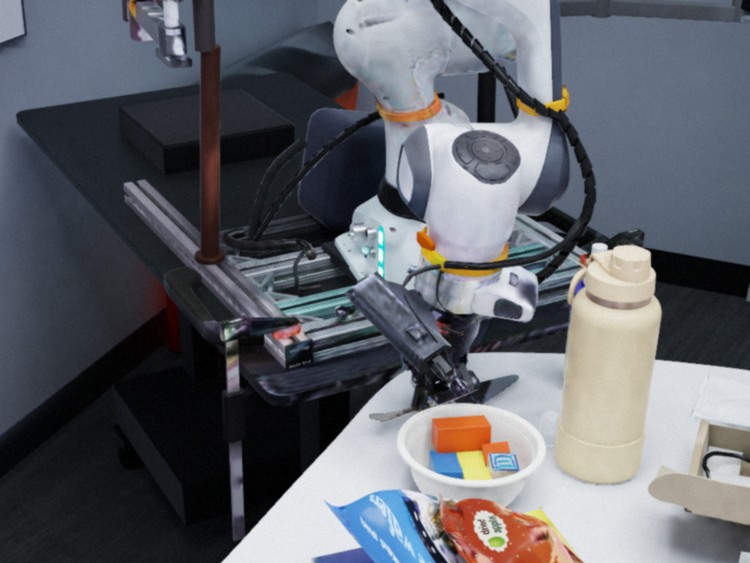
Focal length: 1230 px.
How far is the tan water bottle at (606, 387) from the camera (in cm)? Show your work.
Real size: about 8.9 cm
Edges: (563, 382), (650, 392)
Size in the image = sqrt((650 - 563)^2 + (392 - 382)^2) = 88 px
Distance from the camera = focal length * real size / size in the image = 1230 * 8.9 / 88 = 124.4 cm
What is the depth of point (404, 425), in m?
1.317
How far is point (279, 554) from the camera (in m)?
1.218
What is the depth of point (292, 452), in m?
2.404
